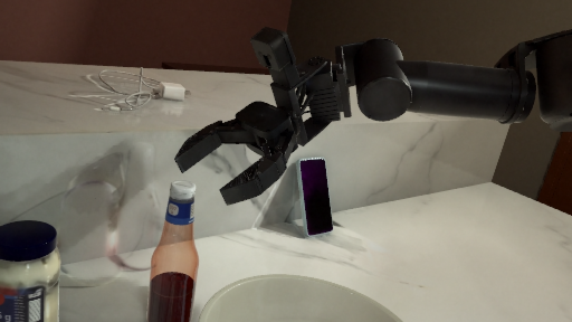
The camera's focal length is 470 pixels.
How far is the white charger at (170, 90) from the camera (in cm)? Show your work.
Physical size ≈ 7.7 cm
Endpoints: (151, 89), (190, 92)
Size in pixels = sqrt((190 - 151)^2 + (92 - 89)^2) = 39 px
Depth = focal length * physical size / size in pixels = 470 * 7.7 / 39 = 92.8 cm
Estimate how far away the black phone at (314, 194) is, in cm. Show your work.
Physical size ≈ 16.0 cm
Endpoints: (310, 157), (319, 235)
Size in pixels = sqrt((319 - 310)^2 + (235 - 157)^2) = 79 px
Depth = focal length * physical size / size in pixels = 470 * 16.0 / 79 = 95.2 cm
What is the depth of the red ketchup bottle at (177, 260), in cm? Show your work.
Physical size ≈ 6.0 cm
Endpoints: (151, 258), (198, 262)
Size in pixels = sqrt((198 - 151)^2 + (262 - 258)^2) = 47 px
Depth = focal length * physical size / size in pixels = 470 * 6.0 / 47 = 60.0 cm
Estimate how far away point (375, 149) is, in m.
1.098
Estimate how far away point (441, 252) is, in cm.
98.7
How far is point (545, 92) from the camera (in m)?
0.639
